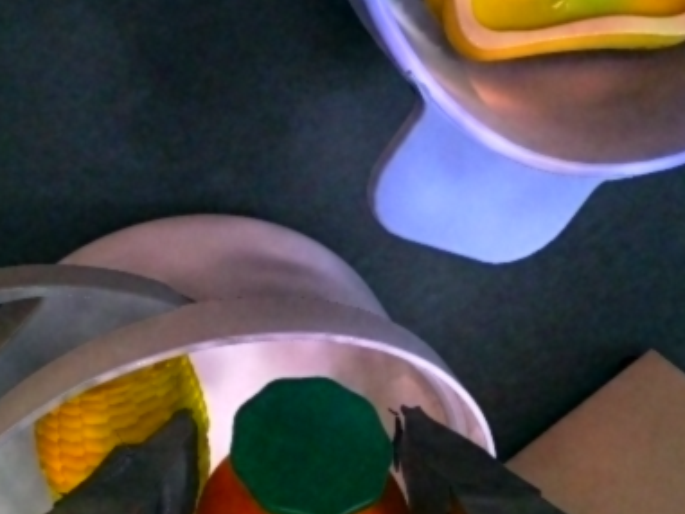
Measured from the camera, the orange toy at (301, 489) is 80 mm away.
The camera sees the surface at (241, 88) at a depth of 137 mm.
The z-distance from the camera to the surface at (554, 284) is 202 mm.
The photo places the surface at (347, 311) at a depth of 109 mm.
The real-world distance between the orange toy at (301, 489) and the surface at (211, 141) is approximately 86 mm.
